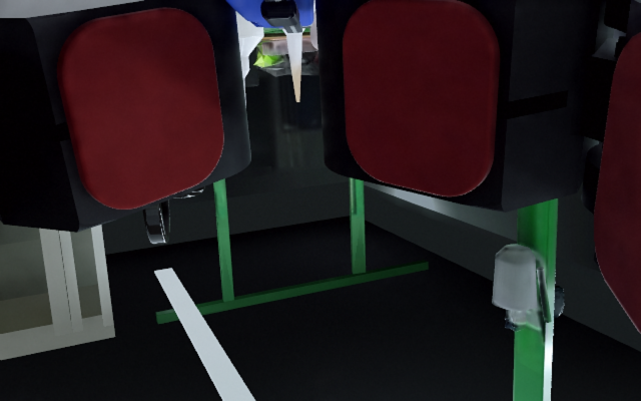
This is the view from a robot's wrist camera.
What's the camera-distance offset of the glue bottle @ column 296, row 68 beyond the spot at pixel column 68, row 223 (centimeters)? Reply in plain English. Depth difference is 46.2 cm.
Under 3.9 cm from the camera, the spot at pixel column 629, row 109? no
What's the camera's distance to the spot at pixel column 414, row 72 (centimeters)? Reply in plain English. 11.1 cm from the camera.
